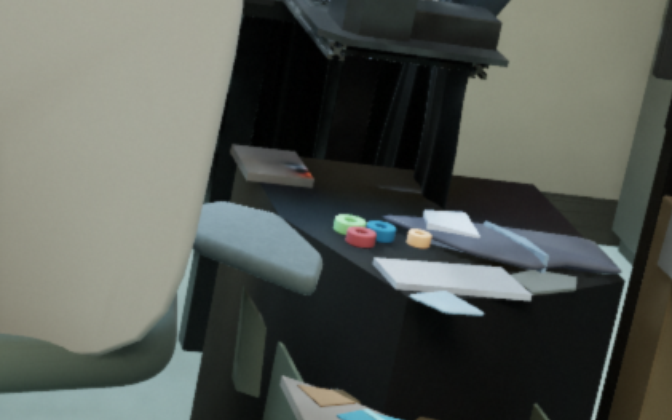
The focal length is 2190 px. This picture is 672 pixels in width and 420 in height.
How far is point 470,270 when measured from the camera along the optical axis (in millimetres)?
2508

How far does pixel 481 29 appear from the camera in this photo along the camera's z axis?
2.523 meters

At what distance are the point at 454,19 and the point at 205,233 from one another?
0.410 m

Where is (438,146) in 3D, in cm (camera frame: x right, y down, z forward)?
(12.8, -8.0, 275.3)

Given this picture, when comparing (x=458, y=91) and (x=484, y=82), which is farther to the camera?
(x=484, y=82)

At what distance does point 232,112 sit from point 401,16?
1.038m

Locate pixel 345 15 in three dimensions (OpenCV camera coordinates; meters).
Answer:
(0.011, -0.220, 2.477)

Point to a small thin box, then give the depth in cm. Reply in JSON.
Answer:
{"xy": [256, 160], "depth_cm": 275.2}

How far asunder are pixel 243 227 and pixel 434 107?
49.6 centimetres

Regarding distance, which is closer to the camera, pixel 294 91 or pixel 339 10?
pixel 339 10

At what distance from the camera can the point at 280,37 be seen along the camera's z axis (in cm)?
354.6

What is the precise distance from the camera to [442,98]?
2.745 meters

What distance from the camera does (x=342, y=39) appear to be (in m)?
2.453

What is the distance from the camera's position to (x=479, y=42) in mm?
2528

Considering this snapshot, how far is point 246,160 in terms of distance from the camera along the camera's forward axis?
108.05 inches

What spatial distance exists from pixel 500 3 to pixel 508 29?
178.8cm

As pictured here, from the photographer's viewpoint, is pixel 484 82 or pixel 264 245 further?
pixel 484 82

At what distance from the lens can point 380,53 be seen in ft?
8.204

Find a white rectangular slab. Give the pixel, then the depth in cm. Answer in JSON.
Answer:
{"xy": [482, 277], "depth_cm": 249.5}
